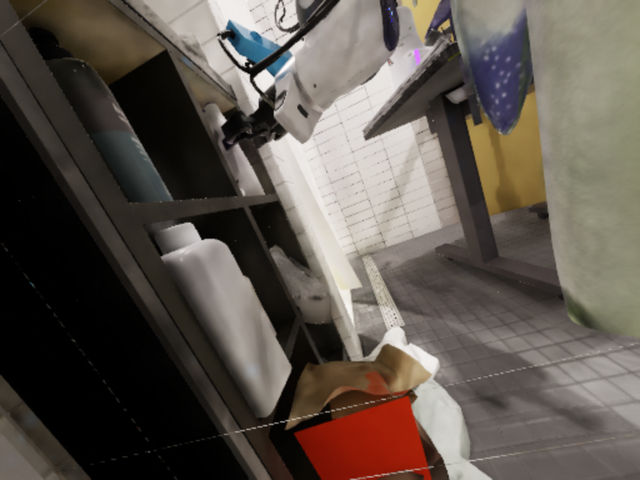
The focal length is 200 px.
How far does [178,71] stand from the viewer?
1.006 ft

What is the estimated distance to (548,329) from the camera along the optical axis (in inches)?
23.27

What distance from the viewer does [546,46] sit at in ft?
0.535

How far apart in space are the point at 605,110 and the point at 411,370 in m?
0.335

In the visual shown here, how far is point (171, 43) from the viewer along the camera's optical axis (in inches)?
12.46

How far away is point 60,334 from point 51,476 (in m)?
0.165

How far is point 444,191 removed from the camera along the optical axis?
1557 mm

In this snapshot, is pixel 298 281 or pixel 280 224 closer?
pixel 298 281

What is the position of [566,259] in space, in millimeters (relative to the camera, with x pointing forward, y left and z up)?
(194, -234, -18)

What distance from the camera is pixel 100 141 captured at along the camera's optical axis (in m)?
0.221

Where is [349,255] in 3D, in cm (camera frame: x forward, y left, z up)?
(173.6, -24.9, -13.2)

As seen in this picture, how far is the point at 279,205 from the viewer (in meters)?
0.554

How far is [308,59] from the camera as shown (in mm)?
285

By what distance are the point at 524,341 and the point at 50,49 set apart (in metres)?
1.061

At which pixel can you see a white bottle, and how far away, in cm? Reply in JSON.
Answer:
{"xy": [256, 371], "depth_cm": 20.8}

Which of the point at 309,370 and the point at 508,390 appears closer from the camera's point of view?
the point at 309,370

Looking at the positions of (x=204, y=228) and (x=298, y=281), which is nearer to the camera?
(x=204, y=228)

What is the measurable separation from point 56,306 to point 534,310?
105.2cm
